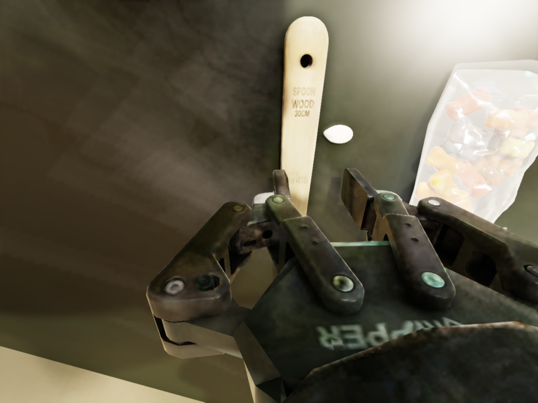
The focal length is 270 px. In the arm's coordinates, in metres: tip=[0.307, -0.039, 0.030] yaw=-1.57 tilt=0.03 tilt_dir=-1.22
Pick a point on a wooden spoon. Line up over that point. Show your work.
Wooden spoon: at (296, 109)
Going straight down, the gripper lands at: (310, 179)
Offset right in the image ≈ -0.012 m
Offset up in the image ≈ 0.044 m
Image right, in the arm's axes = (cos(yaw), sin(yaw)) = (cos(-1.57), sin(-1.57)) = (0.001, -1.000)
Image up, in the arm's axes = (-sin(yaw), cos(yaw)) = (1.000, 0.001)
Move = offset right × image right + offset up × image up = -0.012 × (0.001, -1.000) + 0.044 × (1.000, 0.001) = (0.044, 0.012) m
New position = tip + move = (0.307, -0.039) + (0.044, 0.012) = (0.351, -0.027) m
Distance to move = √(0.044² + 0.012²) = 0.046 m
Already lined up (within 0.02 m)? 0.046 ≥ 0.02, so no
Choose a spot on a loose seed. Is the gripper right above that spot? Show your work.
Loose seed: at (333, 136)
Going straight down, the gripper lands at: (310, 179)
Offset right in the image ≈ 0.014 m
Offset up in the image ≈ 0.026 m
Image right, in the arm's axes = (cos(yaw), sin(yaw)) = (cos(-1.57), sin(-1.57)) = (0.001, -1.000)
Image up, in the arm's axes = (-sin(yaw), cos(yaw)) = (1.000, 0.001)
Move = offset right × image right + offset up × image up = 0.014 × (0.001, -1.000) + 0.026 × (1.000, 0.001) = (0.026, -0.014) m
New position = tip + move = (0.307, -0.039) + (0.026, -0.014) = (0.333, -0.053) m
Distance to move = √(0.026² + (-0.014)²) = 0.030 m
Lined up (within 0.02 m)? 0.030 ≥ 0.02, so no
